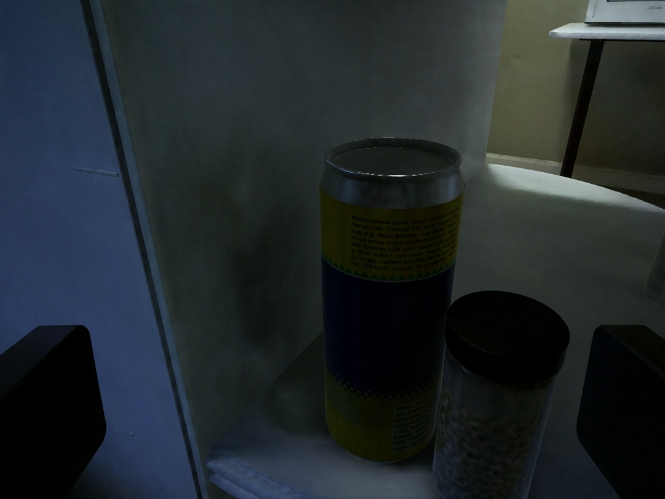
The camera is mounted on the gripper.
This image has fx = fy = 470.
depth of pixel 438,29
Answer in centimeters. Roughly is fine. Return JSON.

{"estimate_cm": 38}

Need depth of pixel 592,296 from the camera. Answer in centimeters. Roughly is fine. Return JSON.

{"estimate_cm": 35}

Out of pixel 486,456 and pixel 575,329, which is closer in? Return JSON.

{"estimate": "pixel 486,456"}

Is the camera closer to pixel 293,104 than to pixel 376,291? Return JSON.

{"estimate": false}

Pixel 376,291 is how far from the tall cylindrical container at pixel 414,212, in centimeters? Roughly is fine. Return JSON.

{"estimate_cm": 3}

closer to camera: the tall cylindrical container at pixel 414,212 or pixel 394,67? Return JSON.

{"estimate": "tall cylindrical container at pixel 414,212"}

